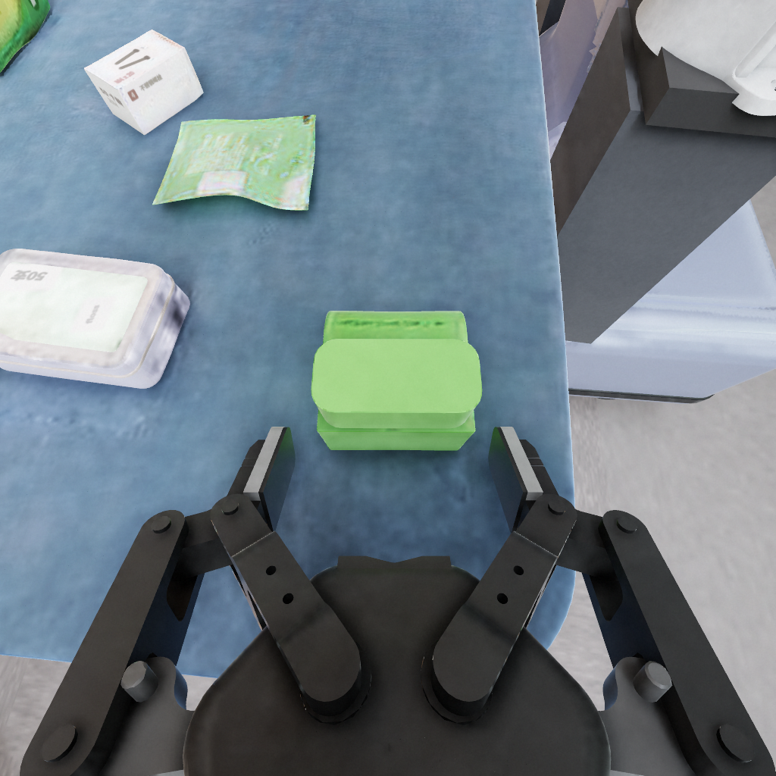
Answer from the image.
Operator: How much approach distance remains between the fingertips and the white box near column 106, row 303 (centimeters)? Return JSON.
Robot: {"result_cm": 4.6}
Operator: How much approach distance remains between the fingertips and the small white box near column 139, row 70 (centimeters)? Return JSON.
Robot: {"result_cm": 19.2}
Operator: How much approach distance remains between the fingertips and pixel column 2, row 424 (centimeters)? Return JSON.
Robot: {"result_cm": 2.1}
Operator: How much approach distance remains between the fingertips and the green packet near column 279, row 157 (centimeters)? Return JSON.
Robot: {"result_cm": 16.7}
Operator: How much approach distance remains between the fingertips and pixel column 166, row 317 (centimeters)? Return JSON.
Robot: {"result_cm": 5.5}
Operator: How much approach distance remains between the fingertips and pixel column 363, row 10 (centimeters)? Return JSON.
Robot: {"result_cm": 32.0}
